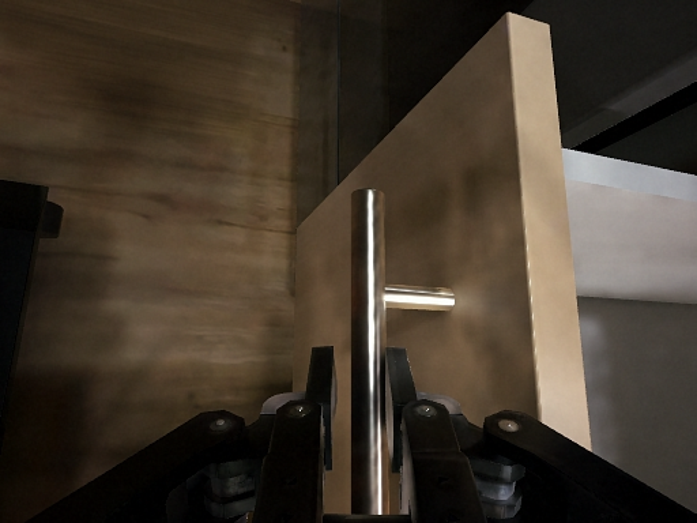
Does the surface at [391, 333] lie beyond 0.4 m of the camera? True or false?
false

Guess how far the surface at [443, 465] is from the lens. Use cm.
Close to 9.3 cm.

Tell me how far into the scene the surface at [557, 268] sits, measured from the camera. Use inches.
About 5.7 in from the camera.

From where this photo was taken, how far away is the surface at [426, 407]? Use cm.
11.8 cm, roughly.

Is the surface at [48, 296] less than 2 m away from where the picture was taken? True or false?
true

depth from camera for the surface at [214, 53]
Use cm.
The depth is 86.9 cm.

